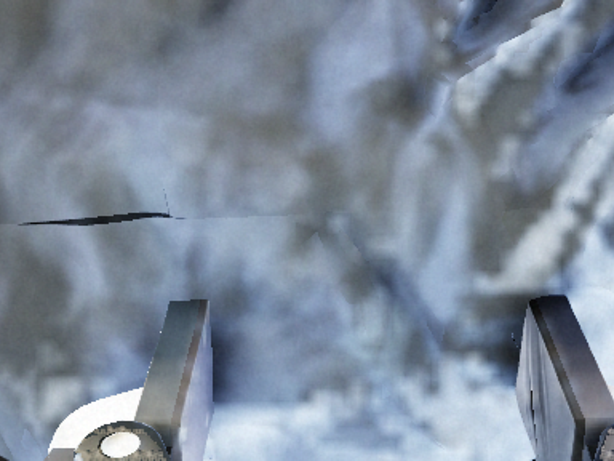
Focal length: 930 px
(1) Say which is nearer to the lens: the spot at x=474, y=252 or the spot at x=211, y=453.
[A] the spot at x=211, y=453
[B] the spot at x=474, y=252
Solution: [B]
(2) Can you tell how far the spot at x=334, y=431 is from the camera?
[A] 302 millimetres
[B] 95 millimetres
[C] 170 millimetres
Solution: [C]
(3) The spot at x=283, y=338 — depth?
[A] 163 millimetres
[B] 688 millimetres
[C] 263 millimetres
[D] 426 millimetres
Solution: [A]
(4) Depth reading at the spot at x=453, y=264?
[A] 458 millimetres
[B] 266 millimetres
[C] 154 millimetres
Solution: [C]
